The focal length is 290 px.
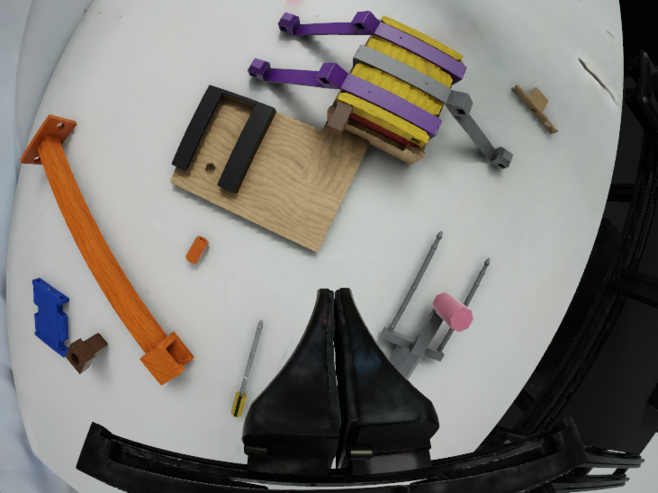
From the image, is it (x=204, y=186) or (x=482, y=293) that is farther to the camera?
(x=482, y=293)

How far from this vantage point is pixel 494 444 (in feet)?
0.858

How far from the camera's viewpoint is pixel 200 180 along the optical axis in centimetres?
22.8

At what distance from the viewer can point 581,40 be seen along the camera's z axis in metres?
0.212

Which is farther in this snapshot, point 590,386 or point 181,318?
point 590,386

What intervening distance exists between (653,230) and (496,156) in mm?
363

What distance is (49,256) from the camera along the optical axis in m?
0.246

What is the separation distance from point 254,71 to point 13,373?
0.635 meters

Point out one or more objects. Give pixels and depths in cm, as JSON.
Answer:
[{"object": "fork", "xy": [415, 348], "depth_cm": 23.1}, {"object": "yellow block", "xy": [411, 133], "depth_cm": 18.5}, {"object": "post", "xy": [105, 266], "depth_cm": 21.8}, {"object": "blue block", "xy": [49, 300], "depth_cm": 23.9}, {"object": "wooden t-shaped block", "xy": [532, 101], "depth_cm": 21.6}]

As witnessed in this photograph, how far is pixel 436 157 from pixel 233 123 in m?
0.174

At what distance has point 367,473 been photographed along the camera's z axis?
6.3cm

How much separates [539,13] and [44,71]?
62.1 cm

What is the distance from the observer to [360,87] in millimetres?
180

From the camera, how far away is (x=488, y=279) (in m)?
0.251

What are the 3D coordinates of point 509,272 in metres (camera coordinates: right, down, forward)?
(0.175, 0.025, 0.250)

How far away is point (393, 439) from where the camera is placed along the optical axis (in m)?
0.065

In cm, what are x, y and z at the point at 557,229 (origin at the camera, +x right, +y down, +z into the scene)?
(24.0, -1.8, 24.5)
